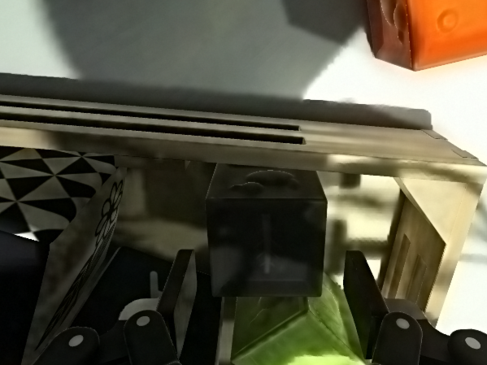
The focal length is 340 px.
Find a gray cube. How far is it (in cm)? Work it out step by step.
Position in the image: (250, 234)
Edges: (207, 230), (326, 230)
Size in pixels = 326 − 207 = 119 px
True size ≈ 5.4 cm
Depth = focal length × true size ÷ size in pixels = 340 × 5.4 ÷ 119 = 15.4 cm
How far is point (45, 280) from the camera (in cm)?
13.1
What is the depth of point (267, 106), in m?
0.192
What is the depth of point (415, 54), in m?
0.130
